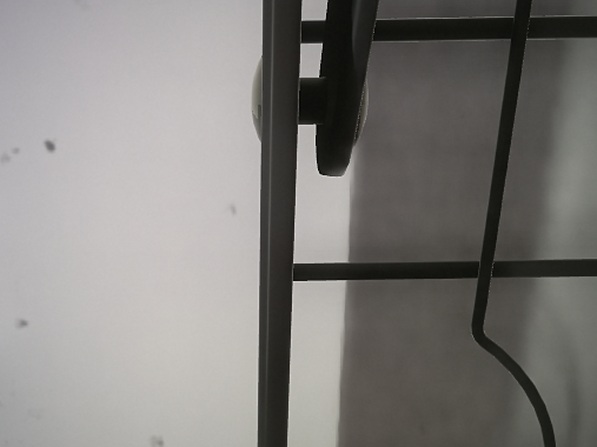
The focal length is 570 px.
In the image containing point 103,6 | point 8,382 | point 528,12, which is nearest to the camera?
point 528,12

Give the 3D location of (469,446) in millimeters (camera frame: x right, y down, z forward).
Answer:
(40, 52, 134)

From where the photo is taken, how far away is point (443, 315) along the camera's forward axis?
4.85 inches

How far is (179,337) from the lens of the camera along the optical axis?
0.399 feet

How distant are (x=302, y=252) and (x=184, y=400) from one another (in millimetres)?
44

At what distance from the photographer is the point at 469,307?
0.12m

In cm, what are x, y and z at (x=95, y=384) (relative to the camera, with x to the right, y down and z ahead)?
(-4.5, 3.6, 12.4)

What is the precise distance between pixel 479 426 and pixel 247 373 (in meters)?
0.06

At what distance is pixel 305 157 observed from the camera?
0.366 feet

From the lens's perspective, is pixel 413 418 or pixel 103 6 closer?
pixel 103 6

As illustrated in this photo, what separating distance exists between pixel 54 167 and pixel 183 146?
0.03 meters

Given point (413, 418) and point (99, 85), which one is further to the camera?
point (413, 418)

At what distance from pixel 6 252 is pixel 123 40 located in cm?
4.9

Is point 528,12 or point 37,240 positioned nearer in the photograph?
point 528,12

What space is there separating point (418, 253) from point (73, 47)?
78mm

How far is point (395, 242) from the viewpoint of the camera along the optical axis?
0.12 m

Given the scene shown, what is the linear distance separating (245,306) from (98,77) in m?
0.05

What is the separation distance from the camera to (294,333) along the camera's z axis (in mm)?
123

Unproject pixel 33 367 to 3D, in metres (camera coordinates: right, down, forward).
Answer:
(-0.059, 0.032, 0.122)

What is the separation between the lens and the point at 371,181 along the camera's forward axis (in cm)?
11.4

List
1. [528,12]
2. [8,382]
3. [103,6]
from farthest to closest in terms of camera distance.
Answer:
1. [8,382]
2. [103,6]
3. [528,12]

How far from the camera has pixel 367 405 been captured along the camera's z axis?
0.13m

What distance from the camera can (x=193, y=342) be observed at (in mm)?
122
